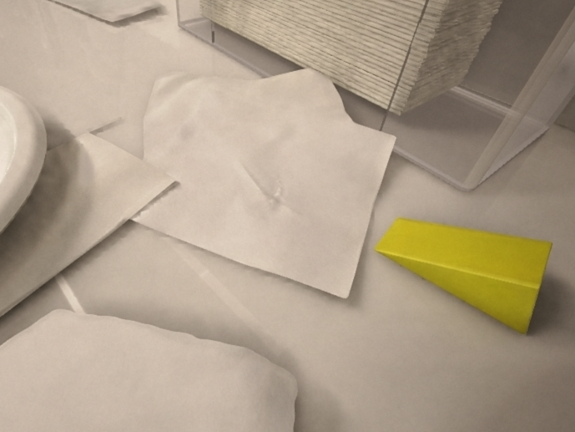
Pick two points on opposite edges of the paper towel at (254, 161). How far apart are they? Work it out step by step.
Physical size ≈ 14.6 cm
Opposite edges: (143, 127), (375, 198)
Apparent size = sqrt((375 - 143)^2 + (198 - 127)^2) = 243 px
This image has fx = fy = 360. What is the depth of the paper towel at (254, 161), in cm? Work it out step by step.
Depth = focal length * physical size / apparent size = 360 * 14.6 / 243 = 21.6 cm
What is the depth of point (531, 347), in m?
0.14
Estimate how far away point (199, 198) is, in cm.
19.0
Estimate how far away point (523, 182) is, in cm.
21.1
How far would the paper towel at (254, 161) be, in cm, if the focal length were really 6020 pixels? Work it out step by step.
Depth = focal length * physical size / apparent size = 6020 * 14.6 / 243 = 361.7 cm
